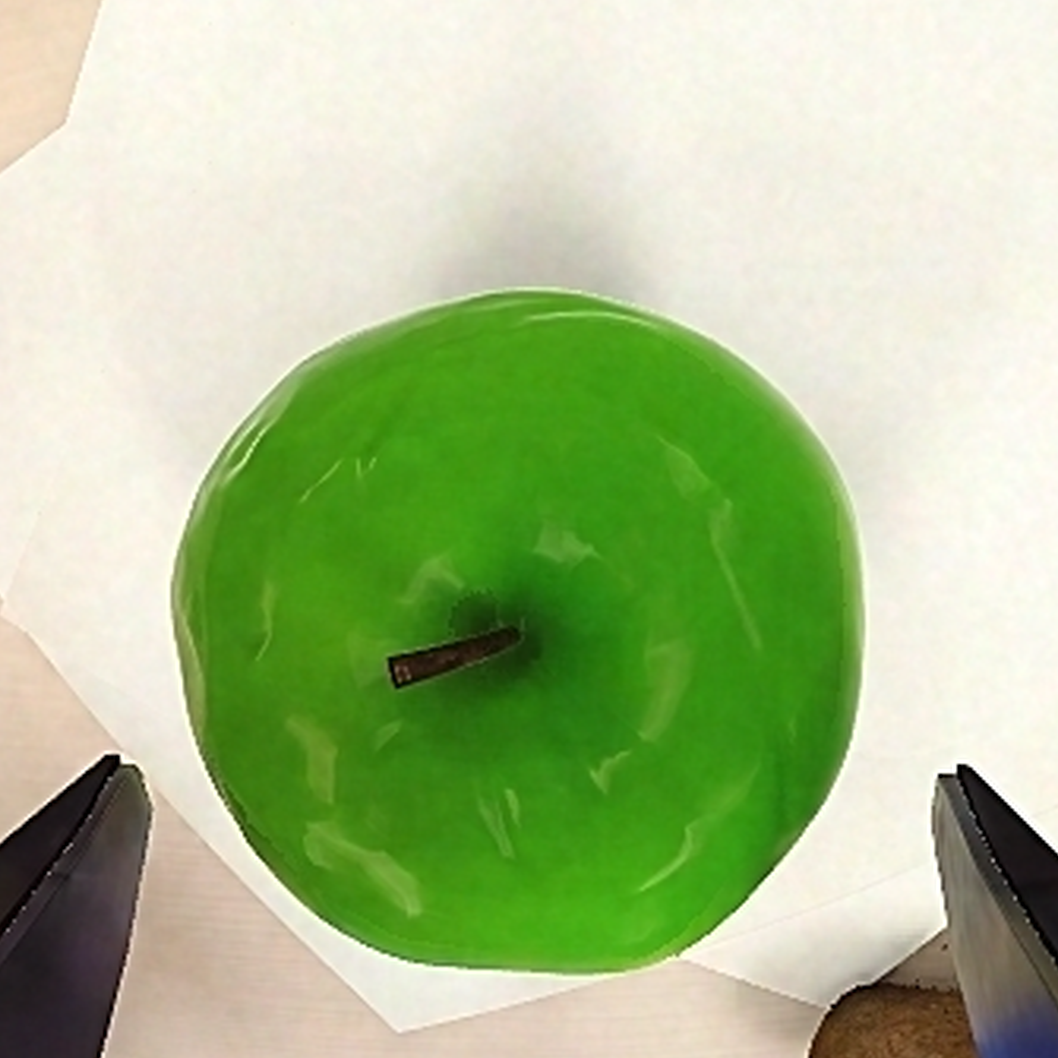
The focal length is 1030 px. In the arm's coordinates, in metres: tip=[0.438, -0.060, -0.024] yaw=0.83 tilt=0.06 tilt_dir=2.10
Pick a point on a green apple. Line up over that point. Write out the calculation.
Green apple: pixel (554, 585)
Spot straight below the gripper: (529, 562)
Offset right in the image ≈ 0.006 m
Offset up in the image ≈ 0.029 m (measured parallel to the ground, though from here the point appears below the landing spot)
Image right, in the arm's axes = (cos(yaw), sin(yaw)) = (cos(0.83), sin(0.83)) = (0.675, 0.738)
Image up, in the arm's axes = (-sin(yaw), cos(yaw)) = (-0.738, 0.675)
Move = offset right * image right + offset up * image up = 0.006 * (0.675, 0.738) + 0.029 * (-0.738, 0.675) = (-0.017, 0.024) m
Target = tip + move = (0.438, -0.060) + (-0.017, 0.024) = (0.421, -0.036) m
Distance to move = sqrt((-0.017)^2 + 0.024^2) = 0.029 m
Lined up before the move (within 0.02 m)? 0.029 >= 0.02, so no
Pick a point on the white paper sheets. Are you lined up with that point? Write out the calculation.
White paper sheets: pixel (55, 295)
Spot straight below the gripper: (529, 562)
Offset right in the image ≈ -0.077 m
Offset up in the image ≈ 0.041 m
Image right, in the arm's axes = (cos(yaw), sin(yaw)) = (cos(0.83), sin(0.83)) = (0.675, 0.738)
Image up, in the arm's axes = (-sin(yaw), cos(yaw)) = (-0.738, 0.675)
Move = offset right * image right + offset up * image up = -0.077 * (0.675, 0.738) + 0.041 * (-0.738, 0.675) = (-0.082, -0.029) m
Target = tip + move = (0.438, -0.060) + (-0.082, -0.029) = (0.356, -0.089) m
Distance to move = sqrt((-0.082)^2 + (-0.029)^2) = 0.087 m
Lined up (within 0.02 m)? 0.087 >= 0.02, so no
